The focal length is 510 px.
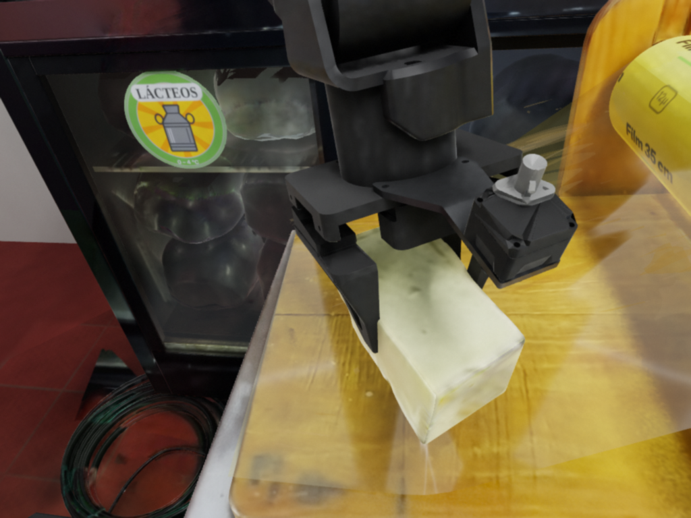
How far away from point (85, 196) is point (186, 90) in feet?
1.118

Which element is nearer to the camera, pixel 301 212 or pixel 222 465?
pixel 301 212

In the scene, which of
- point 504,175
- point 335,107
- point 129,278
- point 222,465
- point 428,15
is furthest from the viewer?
point 129,278

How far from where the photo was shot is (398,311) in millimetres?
263

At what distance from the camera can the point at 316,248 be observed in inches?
9.49

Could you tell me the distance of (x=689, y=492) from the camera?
1.017 ft

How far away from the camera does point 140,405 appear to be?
4.655 feet

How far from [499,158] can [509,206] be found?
0.255 ft

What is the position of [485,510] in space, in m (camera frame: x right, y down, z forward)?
(0.085, 0.154, 0.311)

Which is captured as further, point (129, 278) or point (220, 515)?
point (129, 278)

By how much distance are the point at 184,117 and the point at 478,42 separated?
2.430 ft

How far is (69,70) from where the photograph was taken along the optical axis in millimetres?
830

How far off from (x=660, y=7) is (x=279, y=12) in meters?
0.382

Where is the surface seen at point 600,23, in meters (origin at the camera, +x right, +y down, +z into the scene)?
(0.232, -0.214, 0.465)

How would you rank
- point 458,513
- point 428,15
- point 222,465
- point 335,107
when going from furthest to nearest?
point 222,465 > point 458,513 > point 335,107 > point 428,15

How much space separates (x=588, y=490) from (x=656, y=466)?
1.92 inches

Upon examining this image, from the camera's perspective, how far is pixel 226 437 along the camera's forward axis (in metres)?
0.398

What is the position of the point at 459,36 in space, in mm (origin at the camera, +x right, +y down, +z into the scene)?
(49, -95, 218)

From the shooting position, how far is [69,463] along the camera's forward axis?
130.9 cm

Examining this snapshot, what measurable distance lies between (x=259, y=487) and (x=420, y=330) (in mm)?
168

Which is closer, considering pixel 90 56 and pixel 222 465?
pixel 222 465

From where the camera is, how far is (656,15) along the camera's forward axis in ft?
1.494

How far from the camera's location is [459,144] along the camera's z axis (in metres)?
0.261
